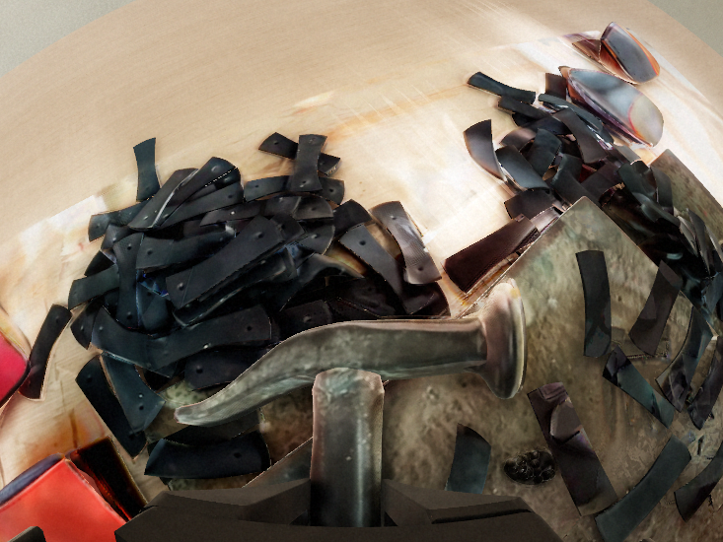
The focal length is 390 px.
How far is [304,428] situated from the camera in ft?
0.525

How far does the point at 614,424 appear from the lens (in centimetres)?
14.2

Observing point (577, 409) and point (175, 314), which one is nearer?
point (577, 409)

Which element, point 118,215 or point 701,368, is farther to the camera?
point 118,215

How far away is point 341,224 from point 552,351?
0.129 m

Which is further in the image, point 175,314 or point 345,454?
point 175,314

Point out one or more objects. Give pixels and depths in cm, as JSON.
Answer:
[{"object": "punched strap", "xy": [427, 271], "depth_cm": 20.5}, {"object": "dark strap", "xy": [678, 385], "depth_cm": 14.6}, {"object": "worn board", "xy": [620, 421], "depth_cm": 14.2}]

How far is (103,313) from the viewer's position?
0.180 m

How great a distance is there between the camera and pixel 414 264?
0.206 meters

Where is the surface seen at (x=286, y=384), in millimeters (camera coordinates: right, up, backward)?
(-28, -43, -141)

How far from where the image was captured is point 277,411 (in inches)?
6.41

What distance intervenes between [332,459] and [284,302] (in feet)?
0.281

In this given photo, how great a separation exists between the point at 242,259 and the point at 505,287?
12.0 cm

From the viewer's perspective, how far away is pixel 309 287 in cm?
18.8

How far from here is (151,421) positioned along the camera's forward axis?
6.06 inches

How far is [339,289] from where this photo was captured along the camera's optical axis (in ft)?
0.636

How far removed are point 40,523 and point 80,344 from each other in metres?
0.110

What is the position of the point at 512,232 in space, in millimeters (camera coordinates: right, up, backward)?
(88, 22, -217)
